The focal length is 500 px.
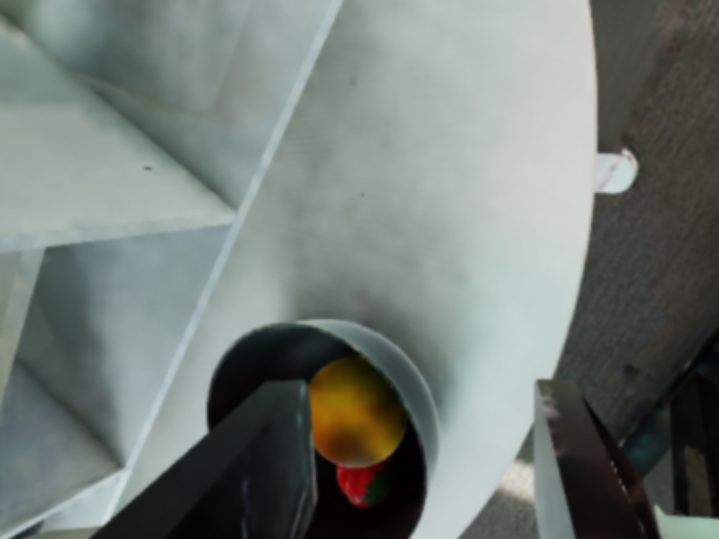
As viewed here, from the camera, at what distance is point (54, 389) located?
48.2 centimetres

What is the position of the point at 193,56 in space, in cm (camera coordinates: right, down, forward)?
(-8.6, -12.7, 33.1)

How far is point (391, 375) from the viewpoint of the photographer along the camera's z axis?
30.6 centimetres

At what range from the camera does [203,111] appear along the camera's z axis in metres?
0.335

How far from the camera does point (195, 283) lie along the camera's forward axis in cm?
36.8

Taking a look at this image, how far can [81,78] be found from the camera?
39.0 cm

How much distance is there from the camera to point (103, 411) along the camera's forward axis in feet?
1.484

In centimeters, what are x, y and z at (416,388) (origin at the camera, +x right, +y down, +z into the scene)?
(4.7, 7.7, 32.0)

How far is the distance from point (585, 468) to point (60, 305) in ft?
1.542

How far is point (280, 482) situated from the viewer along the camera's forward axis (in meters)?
0.068

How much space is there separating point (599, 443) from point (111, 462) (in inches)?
18.46

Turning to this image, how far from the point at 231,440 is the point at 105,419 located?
0.438m

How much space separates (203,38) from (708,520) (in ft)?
1.131

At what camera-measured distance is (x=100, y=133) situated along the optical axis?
0.342 m

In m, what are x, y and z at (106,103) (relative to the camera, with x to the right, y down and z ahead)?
(-0.150, -0.109, 0.380)

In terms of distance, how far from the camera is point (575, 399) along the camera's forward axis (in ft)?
0.198
